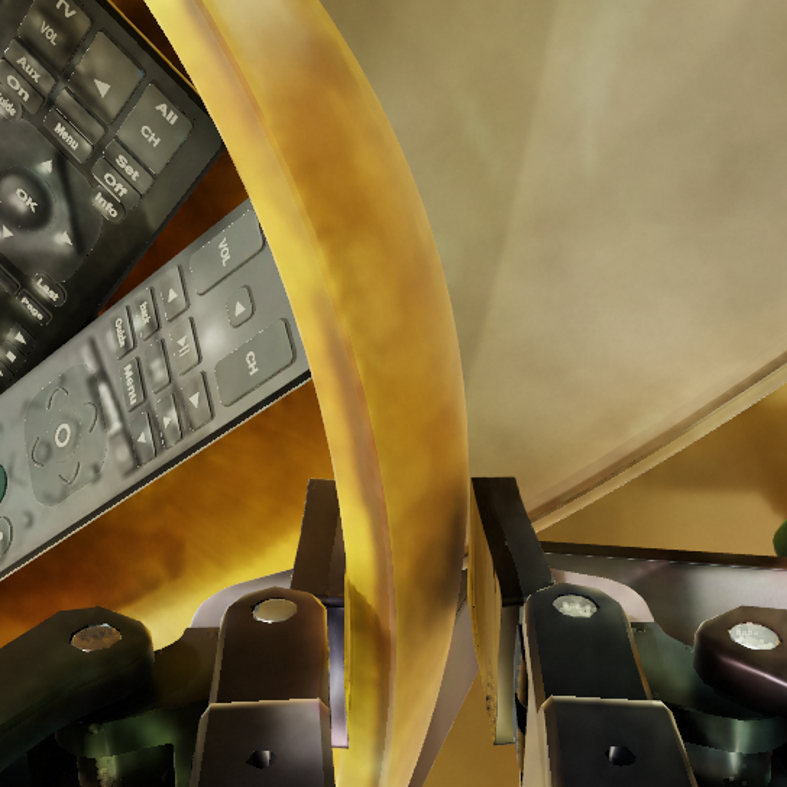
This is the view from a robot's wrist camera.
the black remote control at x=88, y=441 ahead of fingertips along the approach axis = 0.080 metres
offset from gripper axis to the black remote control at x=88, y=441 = 0.074 metres to the left and 0.015 metres down
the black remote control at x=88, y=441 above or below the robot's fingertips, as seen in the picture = above
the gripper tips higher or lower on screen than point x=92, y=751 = higher
